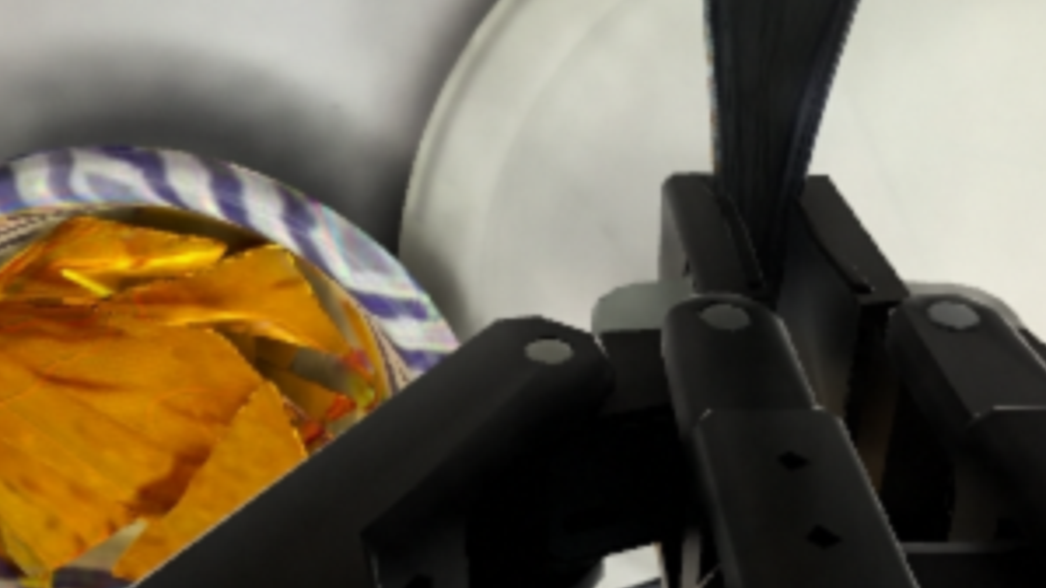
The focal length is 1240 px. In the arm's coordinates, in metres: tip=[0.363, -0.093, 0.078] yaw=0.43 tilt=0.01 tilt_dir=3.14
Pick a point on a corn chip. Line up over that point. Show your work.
Corn chip: at (134, 400)
Spot straight below the gripper: (647, 22)
Error right in the image ≈ -0.115 m
Error up in the image ≈ -0.084 m
Image right, in the arm's axes = (cos(yaw), sin(yaw)) = (cos(0.43), sin(0.43)) = (0.909, 0.417)
Image up, in the arm's axes = (-sin(yaw), cos(yaw)) = (-0.417, 0.909)
Move = error right · image right + error up · image up = -0.115 · (0.909, 0.417) + (-0.084) · (-0.417, 0.909) = (-0.070, -0.124) m
New position = tip + move = (0.363, -0.093) + (-0.070, -0.124) = (0.293, -0.217) m
Distance to move = √((-0.070)² + (-0.124)²) = 0.142 m
Already lined up (within 0.02 m)? 0.142 ≥ 0.02, so no
